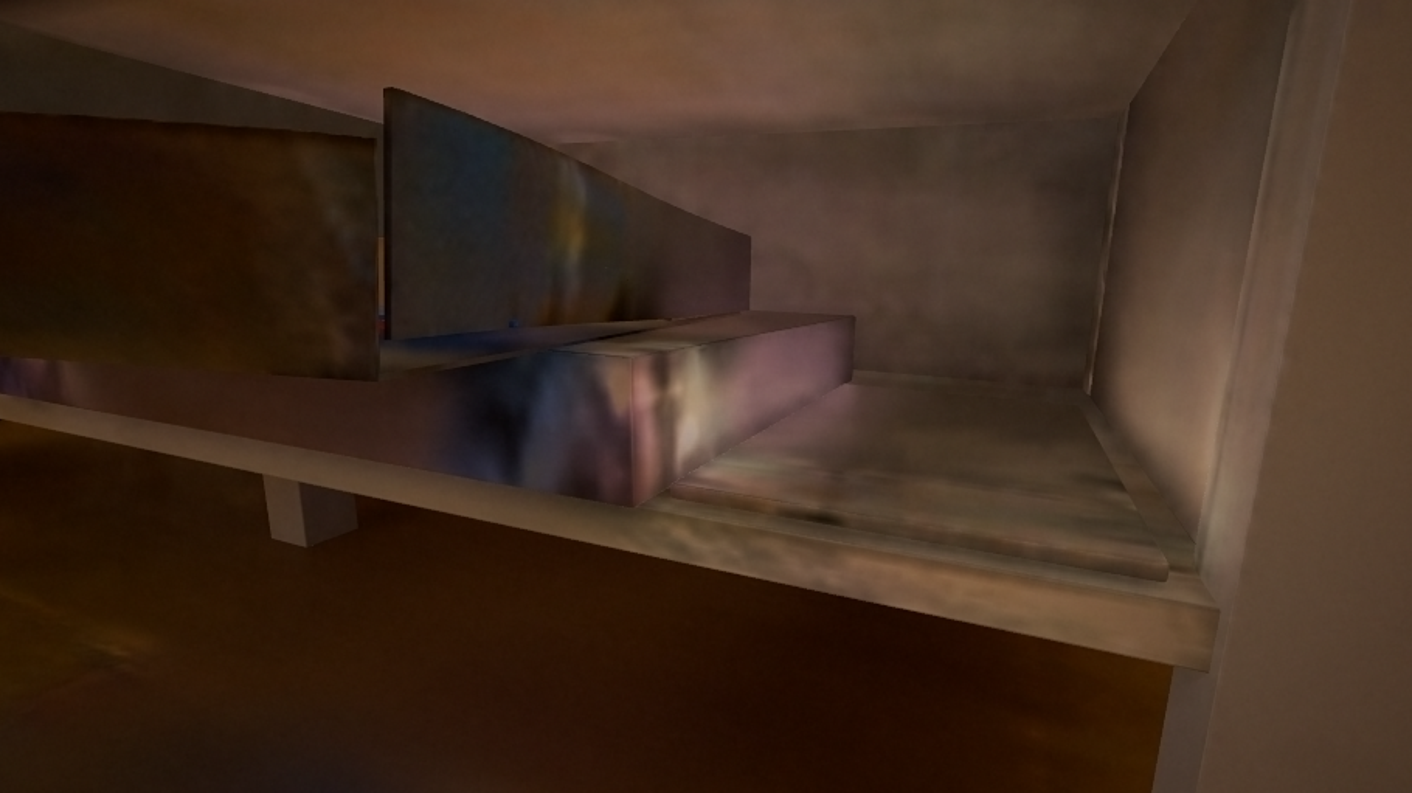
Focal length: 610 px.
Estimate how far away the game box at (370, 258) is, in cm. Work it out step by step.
True size ≈ 4.5 cm
Edges: (370, 138), (370, 381)
Size in pixels = 381 − 138 = 243 px
Distance = focal length × true size / size in pixels = 610 × 4.5 / 243 = 11.3 cm
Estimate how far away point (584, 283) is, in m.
0.18
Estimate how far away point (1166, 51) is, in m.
0.28
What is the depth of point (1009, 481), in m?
0.20
